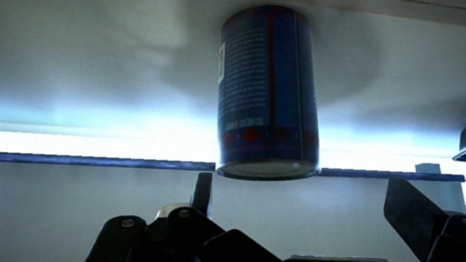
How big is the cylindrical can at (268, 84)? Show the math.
True size ≈ 13.2 cm
Edge pixels: (268, 4), (268, 181)
Size in the image = 181 - 4 = 177 px
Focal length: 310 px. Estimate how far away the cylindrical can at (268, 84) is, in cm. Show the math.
Depth = focal length * true size / size in the image = 310 * 13.2 / 177 = 23.1 cm
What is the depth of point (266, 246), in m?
0.535
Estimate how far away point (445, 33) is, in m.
0.251
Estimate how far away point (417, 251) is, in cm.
12.8
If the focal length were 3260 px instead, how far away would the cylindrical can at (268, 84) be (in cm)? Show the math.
Depth = focal length * true size / size in the image = 3260 * 13.2 / 177 = 243.1 cm
